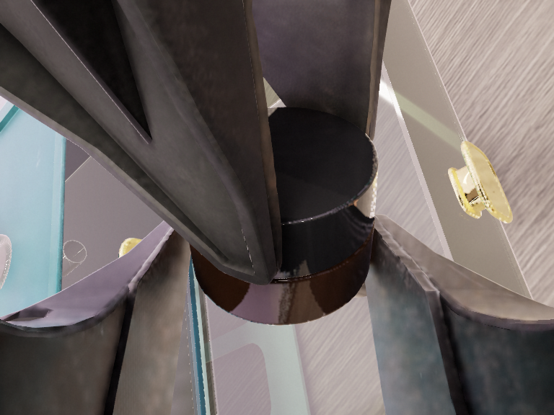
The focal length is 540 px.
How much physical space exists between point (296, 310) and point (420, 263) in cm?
3.2

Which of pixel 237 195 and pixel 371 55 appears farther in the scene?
pixel 371 55

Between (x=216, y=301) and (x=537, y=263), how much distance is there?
0.191 meters

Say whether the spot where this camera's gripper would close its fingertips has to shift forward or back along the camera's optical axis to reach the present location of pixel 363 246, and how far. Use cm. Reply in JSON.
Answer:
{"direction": "back", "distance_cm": 2.3}

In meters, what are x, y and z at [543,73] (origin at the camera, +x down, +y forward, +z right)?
(-0.070, 0.282, 0.138)

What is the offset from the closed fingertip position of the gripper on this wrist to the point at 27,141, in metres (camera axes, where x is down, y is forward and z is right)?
(-0.040, 0.187, -0.155)

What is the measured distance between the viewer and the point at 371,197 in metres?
0.117

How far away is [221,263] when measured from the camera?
0.110 m

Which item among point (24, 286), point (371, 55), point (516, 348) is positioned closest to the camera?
point (516, 348)

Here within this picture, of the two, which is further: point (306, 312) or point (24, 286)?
point (24, 286)

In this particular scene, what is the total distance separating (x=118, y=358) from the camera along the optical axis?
86 mm

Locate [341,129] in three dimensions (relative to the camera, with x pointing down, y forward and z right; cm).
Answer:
(-1.9, 12.9, 1.5)

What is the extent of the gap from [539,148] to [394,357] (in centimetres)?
20.1

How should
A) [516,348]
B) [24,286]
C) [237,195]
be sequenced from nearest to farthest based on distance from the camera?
[516,348]
[237,195]
[24,286]

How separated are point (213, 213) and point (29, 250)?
8.61 inches

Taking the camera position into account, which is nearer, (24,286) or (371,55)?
(371,55)

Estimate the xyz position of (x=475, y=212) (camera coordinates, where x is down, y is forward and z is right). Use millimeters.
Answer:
(2, 237, 87)

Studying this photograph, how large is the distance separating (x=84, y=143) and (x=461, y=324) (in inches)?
2.83

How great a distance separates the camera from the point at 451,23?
1.084 feet

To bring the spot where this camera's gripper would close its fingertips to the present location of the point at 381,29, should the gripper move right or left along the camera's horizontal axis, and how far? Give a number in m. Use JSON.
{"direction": "right", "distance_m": 0.022}

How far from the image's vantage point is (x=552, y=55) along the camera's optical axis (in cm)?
28.1

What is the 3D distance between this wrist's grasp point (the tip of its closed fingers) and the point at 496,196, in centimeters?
12.9

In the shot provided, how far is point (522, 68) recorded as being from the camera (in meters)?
0.290

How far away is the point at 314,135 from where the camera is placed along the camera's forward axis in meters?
0.127

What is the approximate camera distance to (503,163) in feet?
0.932

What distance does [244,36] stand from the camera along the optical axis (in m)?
0.074

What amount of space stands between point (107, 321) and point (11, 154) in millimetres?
308
